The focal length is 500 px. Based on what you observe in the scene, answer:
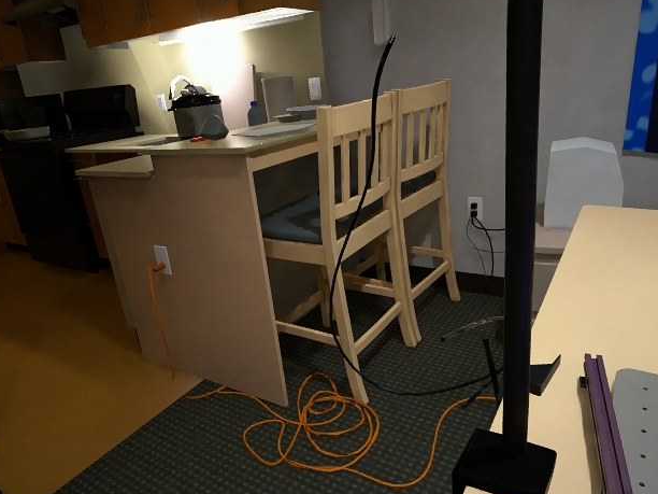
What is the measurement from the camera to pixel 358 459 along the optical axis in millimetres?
1571

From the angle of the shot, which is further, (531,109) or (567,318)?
(567,318)

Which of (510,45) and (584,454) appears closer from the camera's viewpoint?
(510,45)

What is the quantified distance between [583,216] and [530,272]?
894 millimetres

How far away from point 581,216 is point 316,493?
1.075 metres

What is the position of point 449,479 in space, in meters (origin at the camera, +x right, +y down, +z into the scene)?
(0.359, 0.689, 1.473)

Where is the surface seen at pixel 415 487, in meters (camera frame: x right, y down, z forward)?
(0.255, 0.706, 1.462)

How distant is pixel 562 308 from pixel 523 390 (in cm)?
38.4

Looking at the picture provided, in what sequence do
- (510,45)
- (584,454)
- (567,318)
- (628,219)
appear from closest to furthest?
(510,45), (584,454), (567,318), (628,219)

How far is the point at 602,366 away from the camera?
1.996ft

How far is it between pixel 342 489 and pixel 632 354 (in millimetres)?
1055

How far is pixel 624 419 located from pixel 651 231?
27.09 inches

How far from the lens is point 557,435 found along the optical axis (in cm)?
56.1

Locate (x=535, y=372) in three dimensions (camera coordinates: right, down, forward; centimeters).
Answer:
(26.9, 16.3, 64.2)

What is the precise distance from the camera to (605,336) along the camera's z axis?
2.406 ft

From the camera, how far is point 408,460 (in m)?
1.562

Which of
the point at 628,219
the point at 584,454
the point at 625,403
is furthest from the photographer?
the point at 628,219

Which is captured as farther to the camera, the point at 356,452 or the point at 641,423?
the point at 356,452

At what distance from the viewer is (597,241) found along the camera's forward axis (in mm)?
1062

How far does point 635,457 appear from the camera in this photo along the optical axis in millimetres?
507

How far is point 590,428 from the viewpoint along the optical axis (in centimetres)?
56.6

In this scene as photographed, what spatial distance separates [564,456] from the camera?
0.532 metres

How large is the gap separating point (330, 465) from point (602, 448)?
4.017 feet
